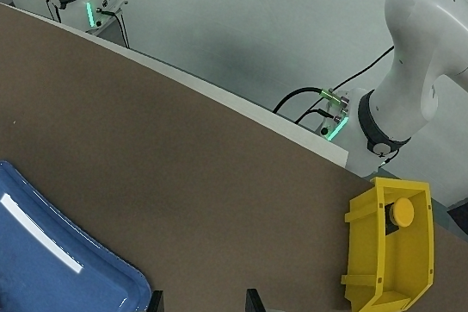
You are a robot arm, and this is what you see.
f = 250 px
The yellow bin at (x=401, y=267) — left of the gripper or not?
No.
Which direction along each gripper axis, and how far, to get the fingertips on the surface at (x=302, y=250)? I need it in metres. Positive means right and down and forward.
(0.129, 0.028, 0.136)
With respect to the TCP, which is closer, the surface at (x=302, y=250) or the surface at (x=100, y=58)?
surface at (x=302, y=250)
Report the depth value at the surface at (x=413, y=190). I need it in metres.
0.233
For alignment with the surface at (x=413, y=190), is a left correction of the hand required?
No.
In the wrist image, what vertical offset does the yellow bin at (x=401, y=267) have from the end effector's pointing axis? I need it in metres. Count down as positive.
0.074
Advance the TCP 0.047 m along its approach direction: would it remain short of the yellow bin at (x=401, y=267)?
Yes.
